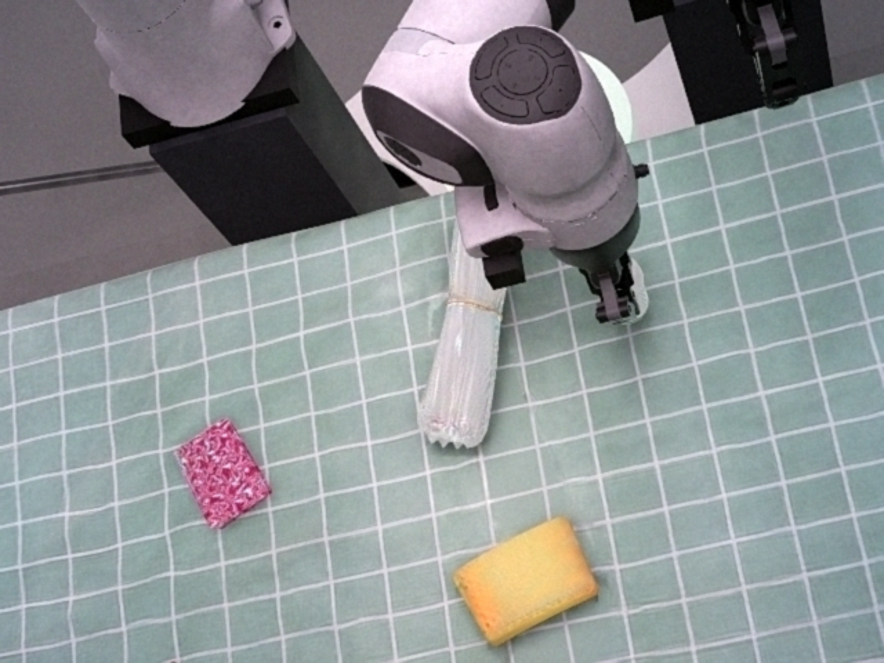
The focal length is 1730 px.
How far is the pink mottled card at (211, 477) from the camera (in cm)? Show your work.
Actual span ~ 5.6 cm
Endpoints: (192, 488), (248, 457)
Span in the image = sqrt((248 - 192)**2 + (488 - 457)**2) = 64 px
Depth = focal length * actual span / span in the image = 1730 * 5.6 / 64 = 151.4 cm
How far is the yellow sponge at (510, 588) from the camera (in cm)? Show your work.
Actual span ~ 10.0 cm
Endpoints: (469, 610), (582, 552)
Span in the image = sqrt((582 - 469)**2 + (610 - 552)**2) = 127 px
Depth = focal length * actual span / span in the image = 1730 * 10.0 / 127 = 136.2 cm
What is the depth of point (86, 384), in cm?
156.1
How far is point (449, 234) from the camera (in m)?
1.518
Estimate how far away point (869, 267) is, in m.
1.395
